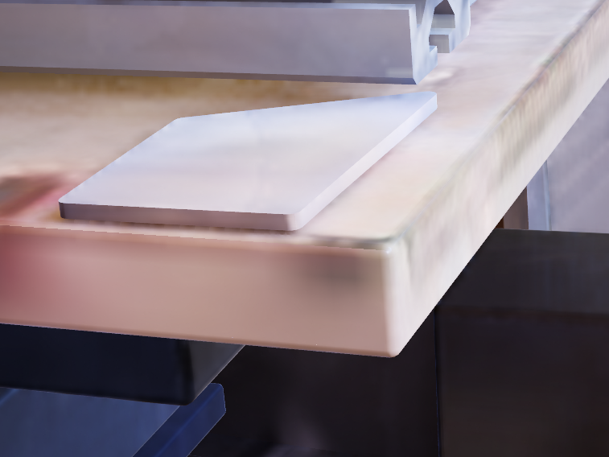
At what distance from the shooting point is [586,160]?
1.497 metres

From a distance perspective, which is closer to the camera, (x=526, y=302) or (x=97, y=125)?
(x=97, y=125)

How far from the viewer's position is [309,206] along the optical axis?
1.067ft

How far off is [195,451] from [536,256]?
1059 mm

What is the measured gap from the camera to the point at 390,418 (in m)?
1.630

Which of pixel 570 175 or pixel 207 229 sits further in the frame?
pixel 570 175

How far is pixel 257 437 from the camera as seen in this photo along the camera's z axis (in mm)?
1705

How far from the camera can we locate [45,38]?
0.401 meters

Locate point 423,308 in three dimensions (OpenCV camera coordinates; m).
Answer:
(0.021, 0.014, 0.331)

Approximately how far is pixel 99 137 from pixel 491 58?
0.089 m

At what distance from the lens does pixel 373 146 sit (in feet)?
1.148

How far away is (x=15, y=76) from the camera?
1.406 ft

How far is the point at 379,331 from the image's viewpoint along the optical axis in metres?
0.319

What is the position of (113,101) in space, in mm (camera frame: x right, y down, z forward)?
(-41, -27, 404)

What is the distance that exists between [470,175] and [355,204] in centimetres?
3.0

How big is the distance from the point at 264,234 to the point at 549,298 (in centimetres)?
32.3

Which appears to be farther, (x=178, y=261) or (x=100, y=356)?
(x=100, y=356)
